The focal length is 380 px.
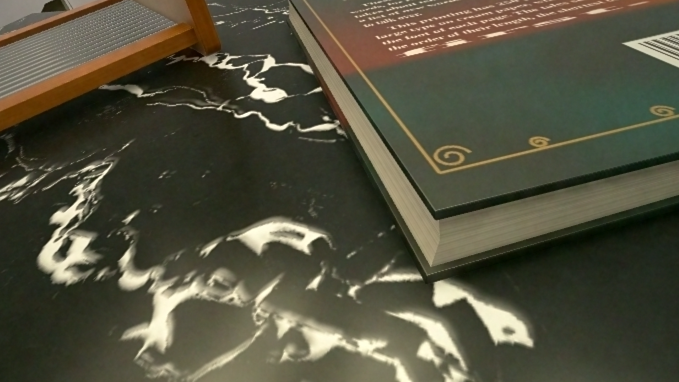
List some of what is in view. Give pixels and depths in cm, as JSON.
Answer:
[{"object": "dark green book", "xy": [494, 111], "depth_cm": 10.8}]

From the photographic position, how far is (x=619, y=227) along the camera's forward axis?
103mm

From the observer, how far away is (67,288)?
0.11 metres

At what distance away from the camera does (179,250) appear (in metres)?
0.12

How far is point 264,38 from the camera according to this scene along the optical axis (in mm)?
232

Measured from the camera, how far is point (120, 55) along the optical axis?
199mm

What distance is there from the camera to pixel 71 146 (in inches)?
6.83

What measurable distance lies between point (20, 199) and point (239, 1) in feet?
0.76

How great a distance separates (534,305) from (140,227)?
0.389 ft

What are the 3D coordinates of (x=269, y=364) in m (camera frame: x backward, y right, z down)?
(-0.088, -0.017, 0.040)

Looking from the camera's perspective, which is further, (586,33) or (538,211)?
(586,33)

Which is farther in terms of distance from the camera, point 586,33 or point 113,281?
point 586,33

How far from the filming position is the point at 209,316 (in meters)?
0.10

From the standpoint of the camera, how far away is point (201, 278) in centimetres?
10.8

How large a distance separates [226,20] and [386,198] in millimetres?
228

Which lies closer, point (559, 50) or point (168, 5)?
point (559, 50)

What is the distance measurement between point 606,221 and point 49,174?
206mm

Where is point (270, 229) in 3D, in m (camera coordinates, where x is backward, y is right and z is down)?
(-0.117, -0.023, 0.012)
